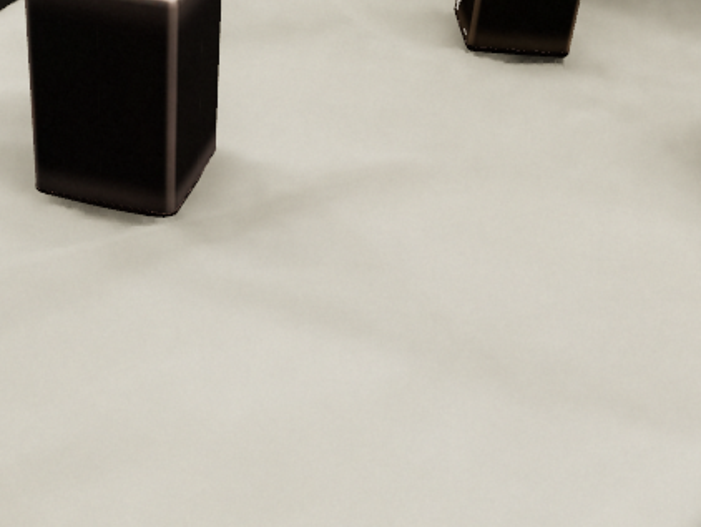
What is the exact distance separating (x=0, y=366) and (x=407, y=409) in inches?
2.36

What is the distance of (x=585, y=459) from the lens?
0.517ft

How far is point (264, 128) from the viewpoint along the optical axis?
22.3 cm

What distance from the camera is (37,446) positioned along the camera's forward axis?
0.15m

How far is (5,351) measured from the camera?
16.4 cm

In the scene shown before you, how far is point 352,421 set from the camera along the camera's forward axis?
15.9 cm

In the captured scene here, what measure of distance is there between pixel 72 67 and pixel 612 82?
0.460 feet

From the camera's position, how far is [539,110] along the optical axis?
23.9 centimetres

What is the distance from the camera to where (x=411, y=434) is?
15.9 cm

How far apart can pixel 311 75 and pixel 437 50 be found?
0.04m

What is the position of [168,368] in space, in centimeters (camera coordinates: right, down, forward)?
(-2.7, 1.5, 16.5)

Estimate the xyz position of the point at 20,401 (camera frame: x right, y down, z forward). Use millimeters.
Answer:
(-46, 19, 156)

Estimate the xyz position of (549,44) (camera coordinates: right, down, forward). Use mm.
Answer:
(50, -55, 263)

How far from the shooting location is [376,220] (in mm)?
201

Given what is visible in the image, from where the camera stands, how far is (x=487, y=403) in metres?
0.17
